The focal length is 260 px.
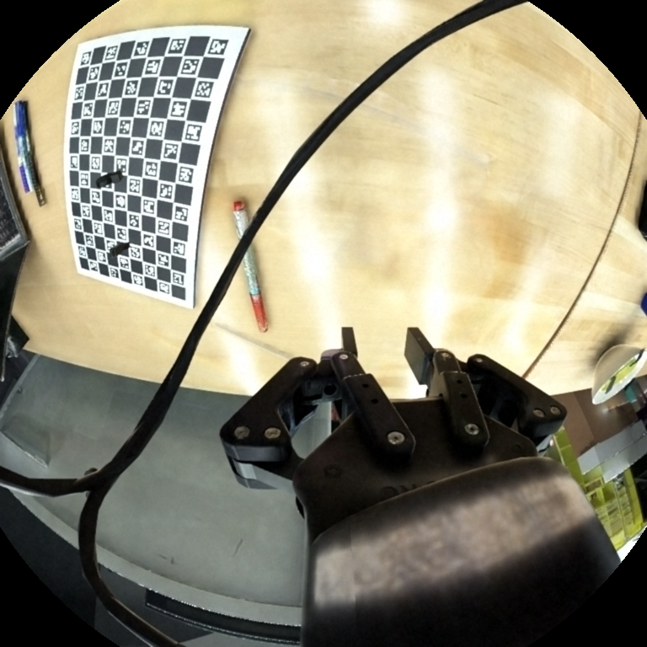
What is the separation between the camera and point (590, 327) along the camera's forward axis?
30.1 cm

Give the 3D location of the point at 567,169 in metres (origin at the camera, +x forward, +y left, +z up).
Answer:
(0.157, -0.257, 0.162)

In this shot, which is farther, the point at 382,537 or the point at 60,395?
the point at 60,395

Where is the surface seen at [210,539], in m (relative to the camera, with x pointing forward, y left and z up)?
(0.345, 0.213, -0.407)

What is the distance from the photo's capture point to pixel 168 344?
1.163 feet

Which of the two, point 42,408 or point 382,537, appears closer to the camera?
point 382,537

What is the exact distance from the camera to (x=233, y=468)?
3.24 inches

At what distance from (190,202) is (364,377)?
0.221m

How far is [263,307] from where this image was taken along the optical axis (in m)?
0.290

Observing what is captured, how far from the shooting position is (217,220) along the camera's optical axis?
0.751 feet

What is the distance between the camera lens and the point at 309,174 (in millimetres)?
201

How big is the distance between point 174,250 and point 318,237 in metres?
0.152

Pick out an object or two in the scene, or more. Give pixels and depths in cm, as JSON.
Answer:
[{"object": "red-capped marker", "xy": [260, 311], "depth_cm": 28.9}, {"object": "white bowl", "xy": [617, 360], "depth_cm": 27.8}]

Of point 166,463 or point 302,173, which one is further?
point 166,463

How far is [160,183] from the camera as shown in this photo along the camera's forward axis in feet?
0.623

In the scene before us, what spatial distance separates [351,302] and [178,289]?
20.3cm

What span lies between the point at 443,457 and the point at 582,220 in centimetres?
34.4

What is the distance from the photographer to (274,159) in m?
0.191
